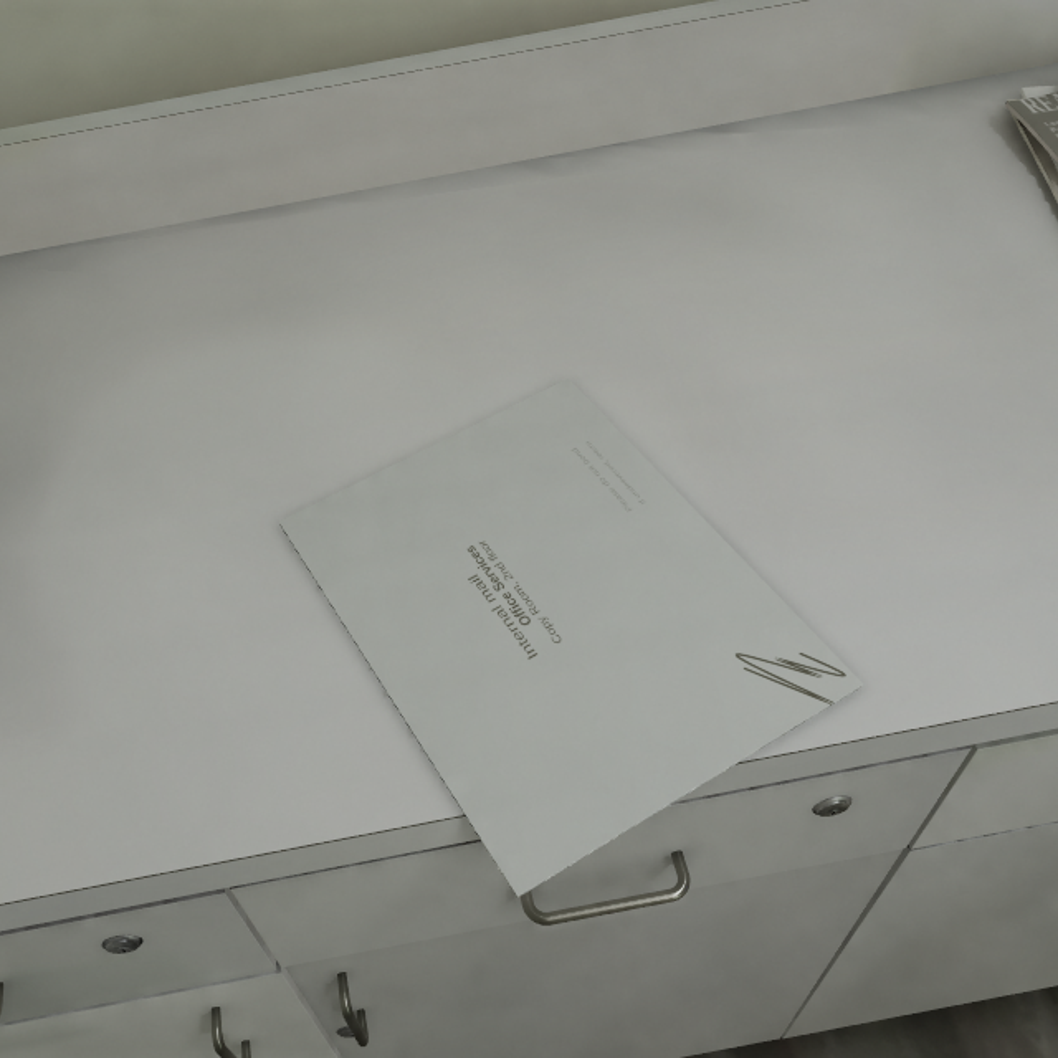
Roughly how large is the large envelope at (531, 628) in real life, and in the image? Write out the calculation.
Real span ≈ 23.5 cm
Opposite edges: (400, 712), (703, 519)
Span in pixels = √((703 - 400)² + (712 - 519)²) = 359 px
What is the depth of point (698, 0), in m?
0.918
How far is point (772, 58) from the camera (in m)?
0.944
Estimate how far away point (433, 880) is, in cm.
70.2
